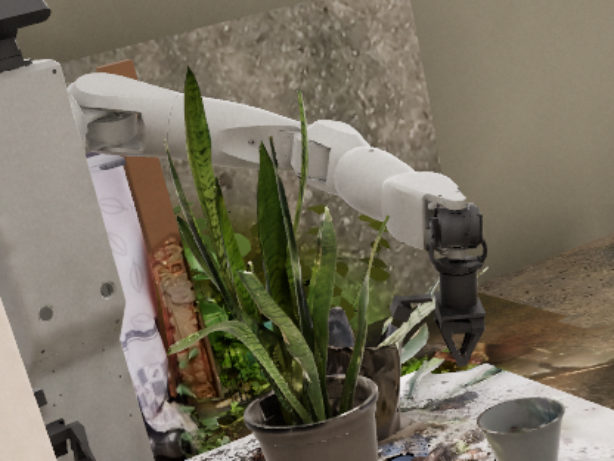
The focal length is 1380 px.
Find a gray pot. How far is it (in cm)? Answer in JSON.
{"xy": [520, 449], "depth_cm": 198.2}
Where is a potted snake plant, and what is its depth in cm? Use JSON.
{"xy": [315, 427], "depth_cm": 195.5}
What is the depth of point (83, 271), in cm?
233.1
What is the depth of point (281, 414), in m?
2.12
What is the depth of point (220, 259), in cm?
201.4
